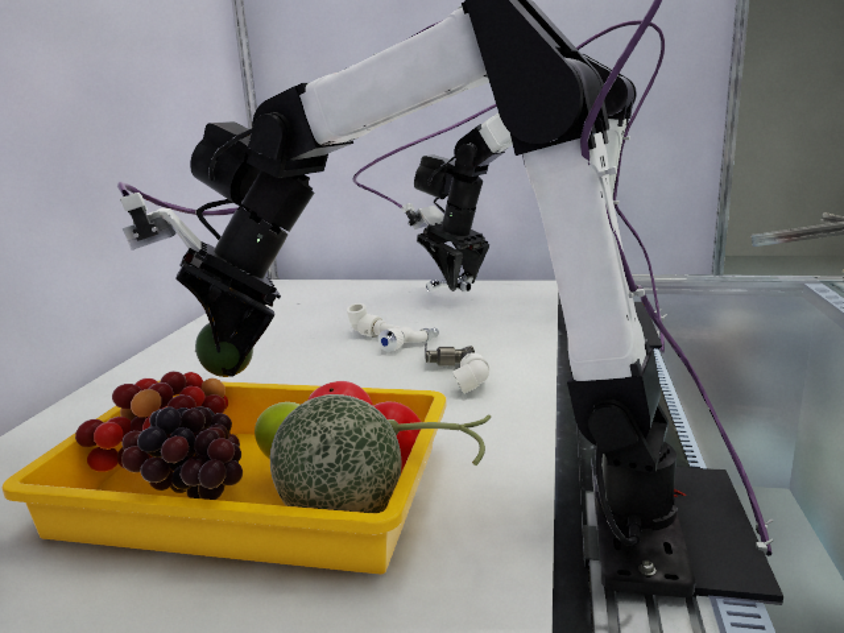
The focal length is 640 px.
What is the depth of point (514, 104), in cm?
48.0
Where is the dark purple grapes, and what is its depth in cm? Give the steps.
Position in the image: (178, 447)
Edge pixels: (122, 452), (241, 452)
Apparent size = 241 − 122 = 119 px
Actual size ≈ 9.9 cm
Distance from the camera = focal length × actual size / apparent size = 640 × 9.9 / 119 = 53.2 cm
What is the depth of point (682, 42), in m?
1.274
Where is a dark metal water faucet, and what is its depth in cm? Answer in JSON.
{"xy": [455, 355], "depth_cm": 94.8}
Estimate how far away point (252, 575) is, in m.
0.542
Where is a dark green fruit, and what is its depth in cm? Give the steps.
Position in the image: (211, 354)
Edge pixels: (196, 337), (231, 367)
Apparent size = √((231 − 196)² + (367 − 337)²) = 46 px
Actual size ≈ 4.8 cm
Distance from the camera = focal length × actual size / apparent size = 640 × 4.8 / 46 = 66.8 cm
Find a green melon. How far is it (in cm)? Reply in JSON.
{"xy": [338, 431], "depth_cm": 53.6}
